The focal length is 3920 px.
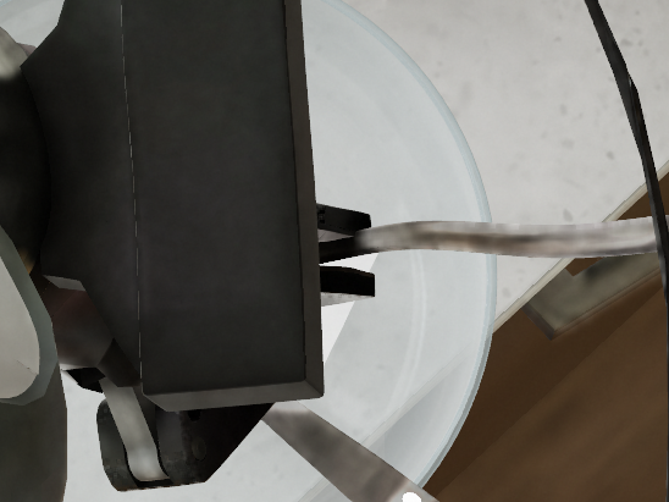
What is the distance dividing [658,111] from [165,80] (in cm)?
30.7

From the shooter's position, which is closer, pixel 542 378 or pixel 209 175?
pixel 209 175

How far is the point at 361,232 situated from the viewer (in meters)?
1.03

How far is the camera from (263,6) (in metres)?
0.85

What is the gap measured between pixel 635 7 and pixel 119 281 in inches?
12.61

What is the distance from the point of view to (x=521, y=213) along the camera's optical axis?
1129 millimetres

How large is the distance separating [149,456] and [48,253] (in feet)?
0.33

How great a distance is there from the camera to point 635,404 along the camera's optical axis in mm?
2035

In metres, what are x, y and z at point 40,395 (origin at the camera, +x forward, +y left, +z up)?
(0.762, 0.057, -0.028)

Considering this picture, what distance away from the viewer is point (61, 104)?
86.9cm

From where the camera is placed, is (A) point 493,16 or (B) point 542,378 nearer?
(A) point 493,16

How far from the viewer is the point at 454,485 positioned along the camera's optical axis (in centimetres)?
202.9

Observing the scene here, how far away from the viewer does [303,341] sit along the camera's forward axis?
84.2 centimetres

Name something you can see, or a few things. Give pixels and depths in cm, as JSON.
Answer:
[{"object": "spoon", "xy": [322, 442], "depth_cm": 105.6}]

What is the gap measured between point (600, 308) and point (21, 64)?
38.0 cm

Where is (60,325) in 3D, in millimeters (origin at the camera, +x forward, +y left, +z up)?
(909, 64, -17)

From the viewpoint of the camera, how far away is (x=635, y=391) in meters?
2.04

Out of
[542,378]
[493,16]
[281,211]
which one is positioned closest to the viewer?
[281,211]
